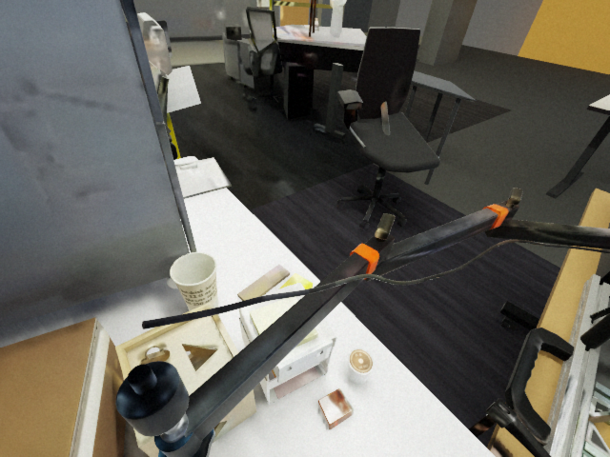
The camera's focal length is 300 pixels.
| camera depth of the paper cup at (204, 288) (centimetres) | 55.0 |
| depth reading for the office chair at (393, 158) (centimetres) | 167.8 |
| real distance the paper cup at (204, 288) to the office chair at (393, 158) (centimetres) | 141.4 |
| more distant: the surface at (304, 431) or the surface at (23, 412) | surface at (304, 431) |
